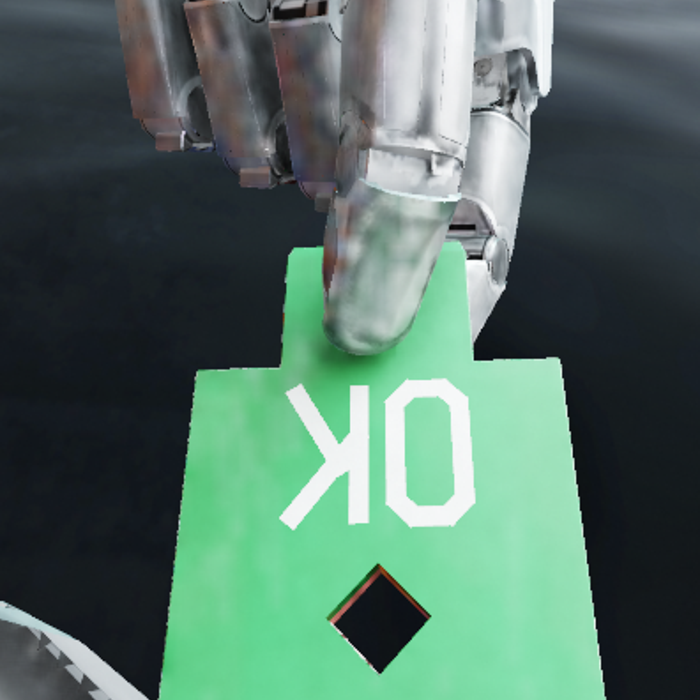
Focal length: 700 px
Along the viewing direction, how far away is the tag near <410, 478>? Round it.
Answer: 4 inches
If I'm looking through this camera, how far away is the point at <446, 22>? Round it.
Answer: 4 inches
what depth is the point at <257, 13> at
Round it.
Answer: 6 inches
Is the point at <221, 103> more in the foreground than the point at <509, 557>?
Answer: no
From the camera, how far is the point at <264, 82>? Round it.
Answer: 6 inches
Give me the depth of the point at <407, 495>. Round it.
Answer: 4 inches
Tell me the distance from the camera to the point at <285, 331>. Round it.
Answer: 5 inches
